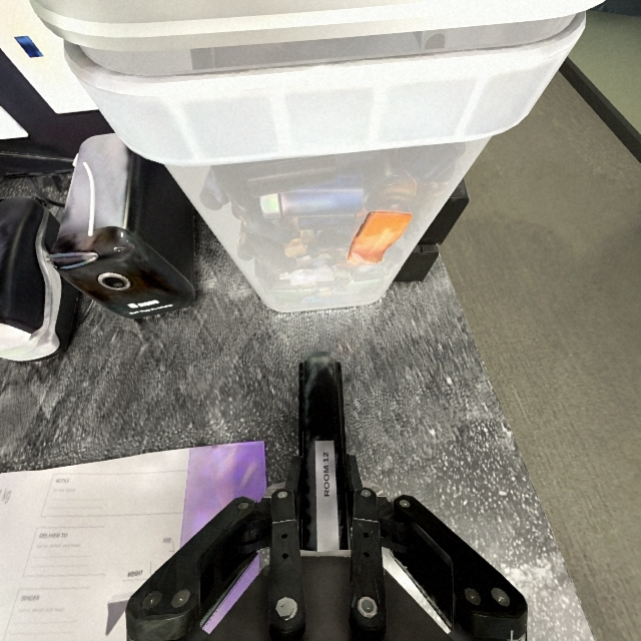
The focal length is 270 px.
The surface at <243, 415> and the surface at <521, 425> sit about 121.9 centimeters from each other.
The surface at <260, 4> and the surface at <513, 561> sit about 35.6 centimeters from each other.
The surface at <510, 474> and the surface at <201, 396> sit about 29.5 centimeters from each other.
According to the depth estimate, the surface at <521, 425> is 105.2 centimeters from the camera.
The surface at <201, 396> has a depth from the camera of 26.5 centimeters.
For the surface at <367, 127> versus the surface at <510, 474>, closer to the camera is the surface at <367, 127>.
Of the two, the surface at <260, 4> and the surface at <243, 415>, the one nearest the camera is the surface at <260, 4>.
